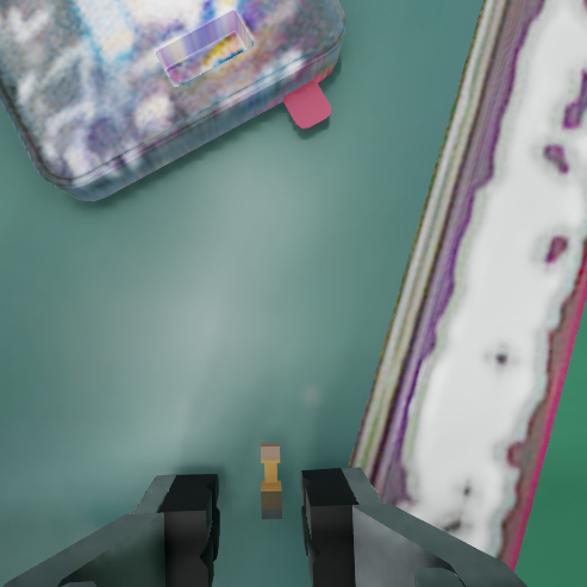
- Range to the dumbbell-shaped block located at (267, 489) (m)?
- 0.080 meters.
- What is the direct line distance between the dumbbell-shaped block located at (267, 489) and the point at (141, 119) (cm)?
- I get 9.8 centimeters.
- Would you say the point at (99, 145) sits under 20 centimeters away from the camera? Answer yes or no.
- Yes
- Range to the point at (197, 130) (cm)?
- About 7.9 centimeters.
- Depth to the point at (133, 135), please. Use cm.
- I'd say 7.6 centimeters.
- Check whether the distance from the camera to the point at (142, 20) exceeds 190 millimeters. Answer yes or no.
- No
